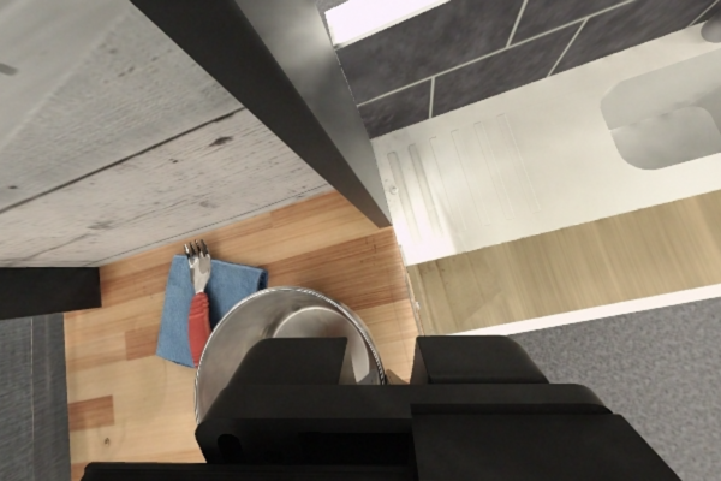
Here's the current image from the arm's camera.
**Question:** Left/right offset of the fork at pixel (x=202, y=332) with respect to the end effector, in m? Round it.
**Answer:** left: 0.16 m

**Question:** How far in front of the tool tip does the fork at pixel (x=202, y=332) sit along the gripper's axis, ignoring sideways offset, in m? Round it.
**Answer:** about 0.06 m

